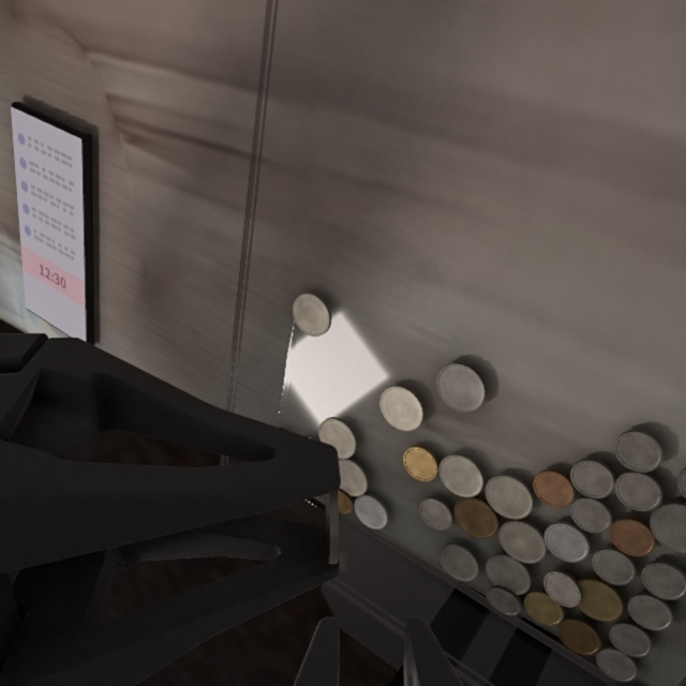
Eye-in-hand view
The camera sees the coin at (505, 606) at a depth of 35 centimeters.
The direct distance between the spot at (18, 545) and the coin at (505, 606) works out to 29 centimeters.
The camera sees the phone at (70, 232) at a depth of 44 centimeters.
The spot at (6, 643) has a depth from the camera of 15 centimeters.
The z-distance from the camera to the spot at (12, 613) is 15 centimeters.
